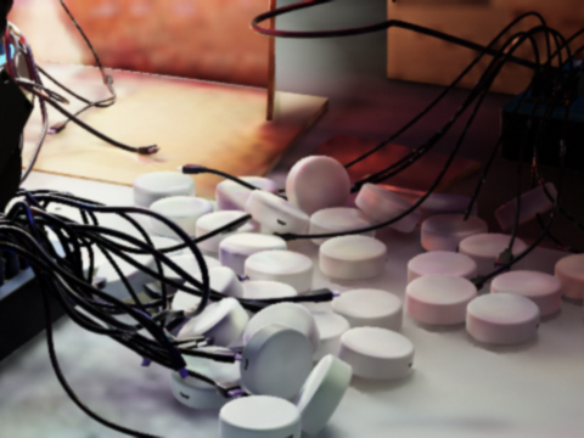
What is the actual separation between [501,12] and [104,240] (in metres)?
0.656

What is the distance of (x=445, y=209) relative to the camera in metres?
1.745

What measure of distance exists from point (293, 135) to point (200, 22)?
0.201 metres

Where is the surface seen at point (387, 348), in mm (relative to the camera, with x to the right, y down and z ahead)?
(62, 84, 1490)

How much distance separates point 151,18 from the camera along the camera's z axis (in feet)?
6.982

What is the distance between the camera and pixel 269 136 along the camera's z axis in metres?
1.959

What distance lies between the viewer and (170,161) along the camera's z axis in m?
1.903

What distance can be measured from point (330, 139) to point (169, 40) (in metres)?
0.246

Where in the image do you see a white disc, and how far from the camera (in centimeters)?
(260,201), 171.2 centimeters

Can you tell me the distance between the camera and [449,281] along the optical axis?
159.7cm

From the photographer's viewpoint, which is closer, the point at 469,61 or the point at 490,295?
the point at 490,295

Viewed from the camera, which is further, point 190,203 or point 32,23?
point 32,23

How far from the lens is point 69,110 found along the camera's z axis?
6.691 ft

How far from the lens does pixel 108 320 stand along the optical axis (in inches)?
56.04

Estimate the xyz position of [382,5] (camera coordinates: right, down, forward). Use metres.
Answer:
(0.095, -0.223, 2.394)

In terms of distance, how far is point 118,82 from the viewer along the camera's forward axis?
2116 millimetres

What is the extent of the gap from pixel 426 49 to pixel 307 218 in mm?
433

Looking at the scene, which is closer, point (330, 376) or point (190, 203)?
point (330, 376)
